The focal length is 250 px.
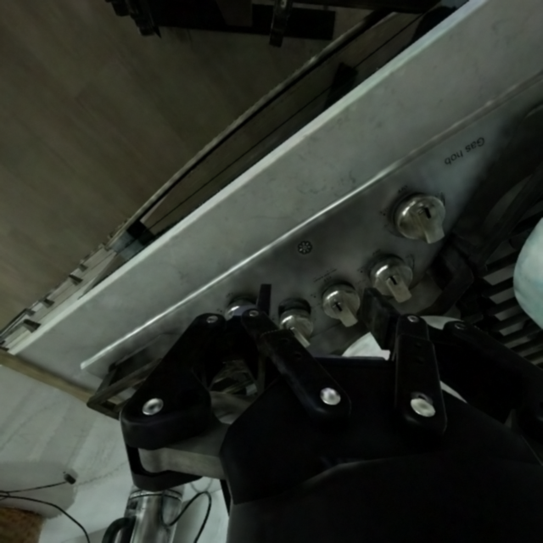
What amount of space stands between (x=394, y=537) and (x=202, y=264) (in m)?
0.286

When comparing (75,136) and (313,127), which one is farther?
(75,136)

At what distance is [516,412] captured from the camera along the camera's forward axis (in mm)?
82

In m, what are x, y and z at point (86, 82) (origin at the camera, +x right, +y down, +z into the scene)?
(-0.674, -0.689, 0.931)

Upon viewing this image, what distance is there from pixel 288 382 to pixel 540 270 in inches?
10.64

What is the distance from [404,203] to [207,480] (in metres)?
0.810

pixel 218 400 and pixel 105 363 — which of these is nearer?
pixel 218 400

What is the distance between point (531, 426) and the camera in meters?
0.074

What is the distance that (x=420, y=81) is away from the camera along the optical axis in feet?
0.691

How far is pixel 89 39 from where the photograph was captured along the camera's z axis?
2.843 feet

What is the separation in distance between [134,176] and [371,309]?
1253 mm

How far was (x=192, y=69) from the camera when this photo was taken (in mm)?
928

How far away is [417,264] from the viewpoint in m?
0.294

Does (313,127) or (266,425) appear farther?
(313,127)

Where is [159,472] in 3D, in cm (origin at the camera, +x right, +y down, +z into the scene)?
(-3.2, 5.7, 7.2)

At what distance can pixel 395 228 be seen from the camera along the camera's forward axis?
272mm

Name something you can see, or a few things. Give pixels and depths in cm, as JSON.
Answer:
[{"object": "oven door", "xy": [127, 235], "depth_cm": 51.8}, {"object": "stove knob", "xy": [389, 279], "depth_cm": 25.8}]

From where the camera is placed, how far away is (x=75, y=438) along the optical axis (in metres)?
0.508
